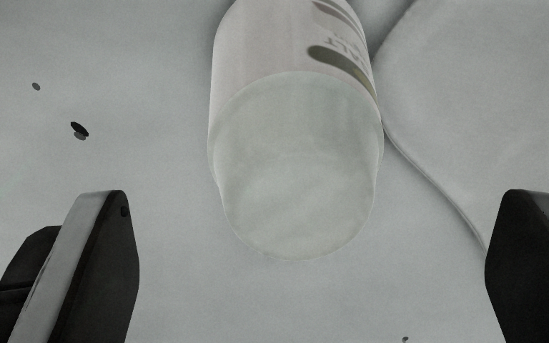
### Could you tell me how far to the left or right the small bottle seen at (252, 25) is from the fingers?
left by 11 millimeters

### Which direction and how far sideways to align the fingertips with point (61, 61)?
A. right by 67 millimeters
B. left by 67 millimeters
B. left by 67 millimeters

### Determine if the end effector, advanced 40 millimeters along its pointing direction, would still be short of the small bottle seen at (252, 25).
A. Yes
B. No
A. Yes

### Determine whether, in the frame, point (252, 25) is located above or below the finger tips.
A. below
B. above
B. above

